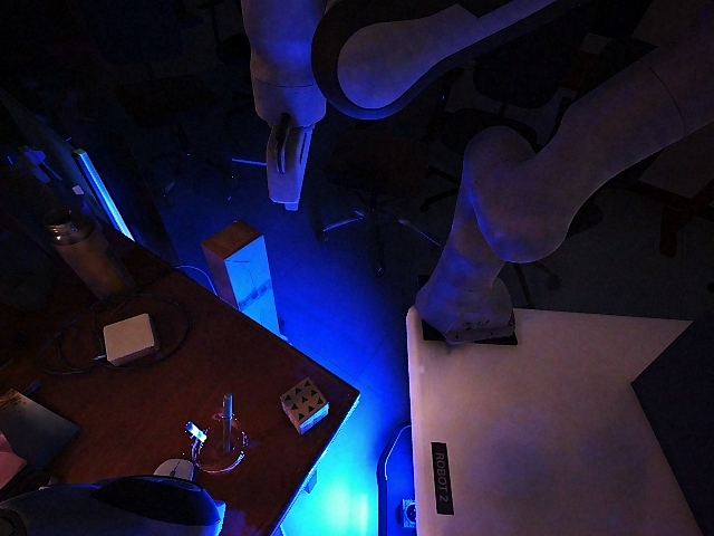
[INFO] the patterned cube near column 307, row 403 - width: 6 cm
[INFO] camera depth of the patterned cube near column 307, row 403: 56 cm
